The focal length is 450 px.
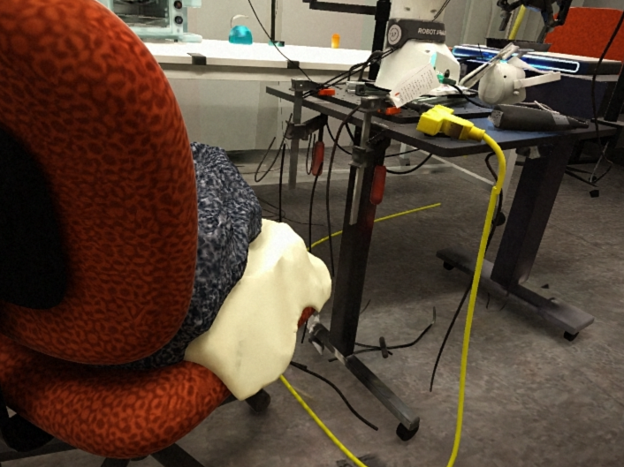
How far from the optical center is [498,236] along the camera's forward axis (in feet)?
7.58

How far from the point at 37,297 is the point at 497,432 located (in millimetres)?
1125

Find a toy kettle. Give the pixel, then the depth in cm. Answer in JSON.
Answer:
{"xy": [238, 36], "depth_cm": 214.6}

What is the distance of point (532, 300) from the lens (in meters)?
1.60

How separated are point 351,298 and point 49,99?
91.1 cm

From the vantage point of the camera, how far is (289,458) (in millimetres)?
1057

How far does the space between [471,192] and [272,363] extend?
2.55 m

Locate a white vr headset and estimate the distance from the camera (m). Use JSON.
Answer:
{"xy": [495, 86], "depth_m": 1.042}

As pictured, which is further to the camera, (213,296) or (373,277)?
(373,277)

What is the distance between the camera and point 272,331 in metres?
0.66

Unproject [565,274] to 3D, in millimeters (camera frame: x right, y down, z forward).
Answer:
(1110, 182, 1991)

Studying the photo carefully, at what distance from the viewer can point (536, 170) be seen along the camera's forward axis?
1.48m

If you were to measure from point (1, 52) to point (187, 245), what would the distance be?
0.751 ft

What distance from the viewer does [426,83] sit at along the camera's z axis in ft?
2.72

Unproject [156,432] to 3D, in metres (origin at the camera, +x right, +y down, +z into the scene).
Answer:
(-0.183, 0.233, 0.537)

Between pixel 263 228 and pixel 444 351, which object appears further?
pixel 444 351

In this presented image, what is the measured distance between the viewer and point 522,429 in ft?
3.91

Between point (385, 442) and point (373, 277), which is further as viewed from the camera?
point (373, 277)

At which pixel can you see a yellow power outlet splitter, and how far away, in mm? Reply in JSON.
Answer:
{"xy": [445, 125], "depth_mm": 770}

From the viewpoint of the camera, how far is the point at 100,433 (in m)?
0.54
